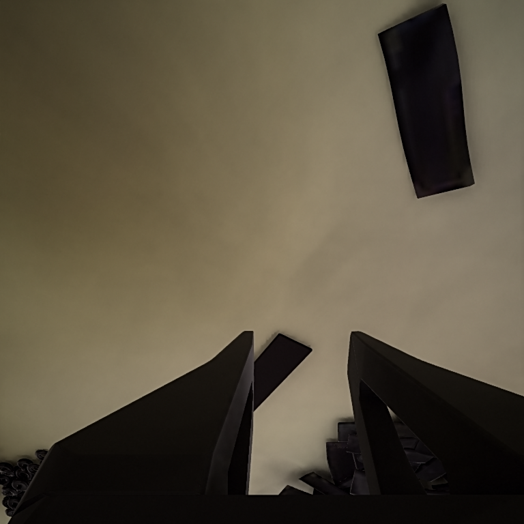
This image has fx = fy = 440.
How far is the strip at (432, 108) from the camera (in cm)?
11.4
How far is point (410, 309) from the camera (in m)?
0.155
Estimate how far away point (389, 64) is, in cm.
11.0
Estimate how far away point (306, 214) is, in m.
0.137
